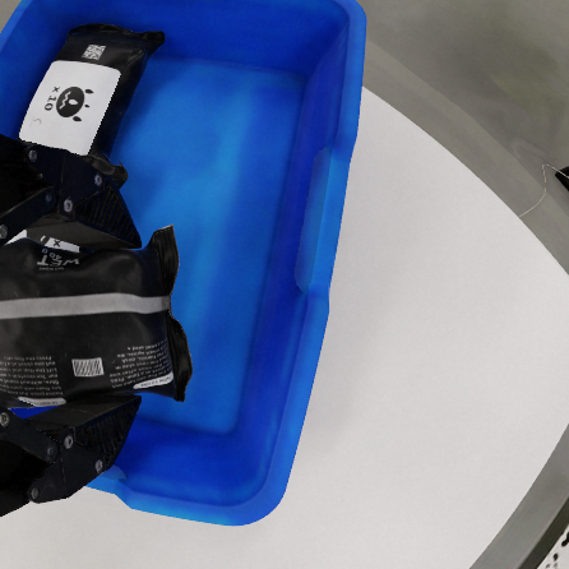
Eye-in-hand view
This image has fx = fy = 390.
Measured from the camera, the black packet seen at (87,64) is 0.21 m away.
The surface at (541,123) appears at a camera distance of 1.19 m.
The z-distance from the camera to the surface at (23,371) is 0.13 m.
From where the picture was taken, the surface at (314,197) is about 0.19 m away.
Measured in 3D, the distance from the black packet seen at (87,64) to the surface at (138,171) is 0.09 m.
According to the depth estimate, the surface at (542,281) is 0.28 m from the camera.
